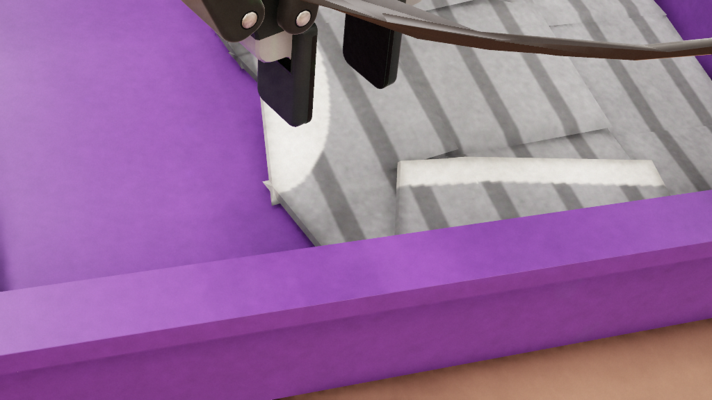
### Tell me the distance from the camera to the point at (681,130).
0.486 meters

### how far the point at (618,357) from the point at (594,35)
0.177 meters

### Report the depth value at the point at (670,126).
0.487 meters

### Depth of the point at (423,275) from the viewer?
0.335 meters

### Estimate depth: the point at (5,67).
0.471 meters

